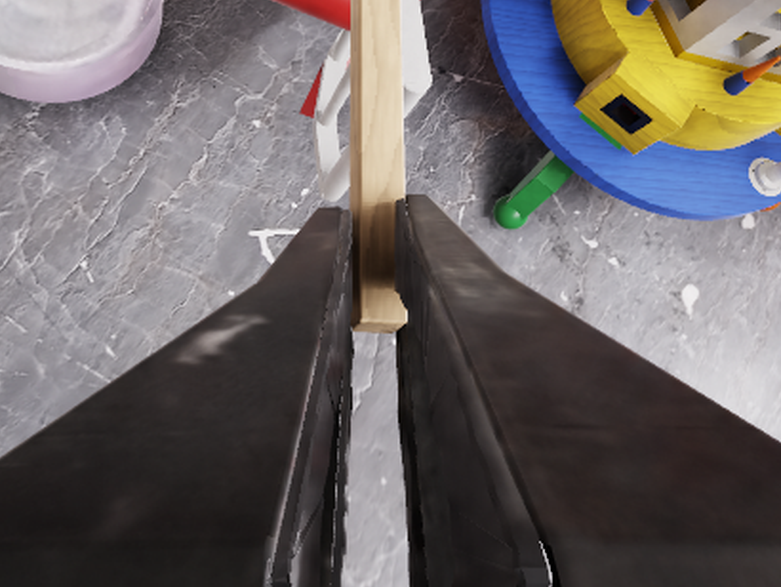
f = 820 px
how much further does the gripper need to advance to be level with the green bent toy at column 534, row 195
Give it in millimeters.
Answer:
189mm along the approach axis.
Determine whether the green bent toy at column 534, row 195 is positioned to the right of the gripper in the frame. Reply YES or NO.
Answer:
YES.
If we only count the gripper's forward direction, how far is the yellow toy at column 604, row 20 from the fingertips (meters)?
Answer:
Around 0.188m to go.
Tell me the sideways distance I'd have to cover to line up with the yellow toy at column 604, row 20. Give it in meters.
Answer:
0.085m right, more or less.
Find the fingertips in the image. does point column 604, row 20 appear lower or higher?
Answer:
In the image, point column 604, row 20 appears higher than the fingertips.
